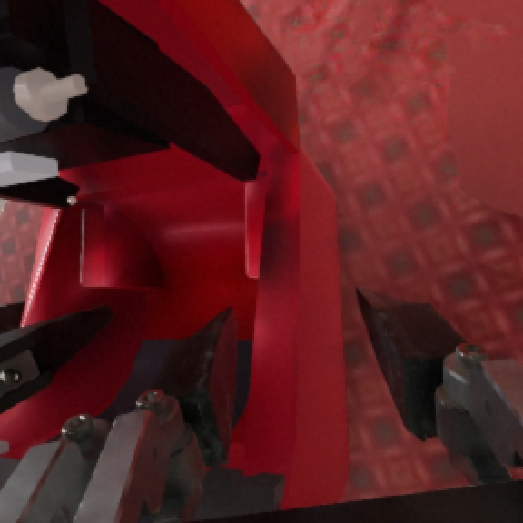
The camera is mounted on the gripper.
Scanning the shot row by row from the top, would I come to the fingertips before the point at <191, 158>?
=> no
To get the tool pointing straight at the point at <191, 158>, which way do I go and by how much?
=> 3.9 centimeters to the left, 5.2 centimeters up
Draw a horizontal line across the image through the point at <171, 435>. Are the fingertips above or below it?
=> above
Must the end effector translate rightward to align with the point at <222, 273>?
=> no
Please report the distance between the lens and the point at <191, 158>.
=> about 14.2 centimeters
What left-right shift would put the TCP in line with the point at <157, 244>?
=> 6.6 centimeters to the left
